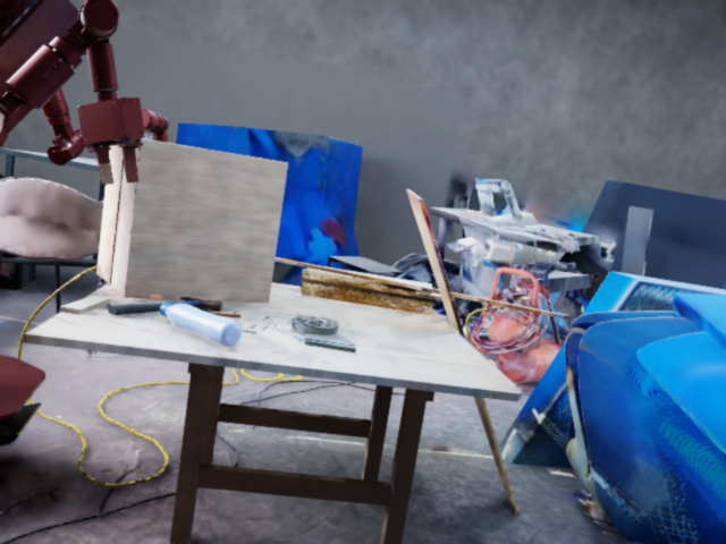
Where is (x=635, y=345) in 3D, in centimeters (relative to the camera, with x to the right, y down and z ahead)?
(77.2, 20.7, 187.8)

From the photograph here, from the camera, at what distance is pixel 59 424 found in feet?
6.926

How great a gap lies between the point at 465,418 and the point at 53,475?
1609 mm

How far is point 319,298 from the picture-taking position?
2.106 m

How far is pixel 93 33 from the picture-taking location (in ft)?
3.894

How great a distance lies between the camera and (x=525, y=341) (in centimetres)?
326.8

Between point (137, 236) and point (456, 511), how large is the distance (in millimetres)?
1186

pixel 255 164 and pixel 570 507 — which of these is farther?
pixel 570 507

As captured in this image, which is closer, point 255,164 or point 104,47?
point 104,47

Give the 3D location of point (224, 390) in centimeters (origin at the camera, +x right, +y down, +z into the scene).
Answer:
(-55.8, 47.6, 266.7)

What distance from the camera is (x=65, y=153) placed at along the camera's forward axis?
6.704 feet

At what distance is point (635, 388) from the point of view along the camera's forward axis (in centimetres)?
186.9

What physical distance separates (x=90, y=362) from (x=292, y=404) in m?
0.873

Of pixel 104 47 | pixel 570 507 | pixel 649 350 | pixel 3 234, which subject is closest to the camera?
pixel 104 47

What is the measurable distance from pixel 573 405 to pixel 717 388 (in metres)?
0.466

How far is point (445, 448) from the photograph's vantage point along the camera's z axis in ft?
7.939

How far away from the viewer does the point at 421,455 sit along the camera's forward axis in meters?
2.322
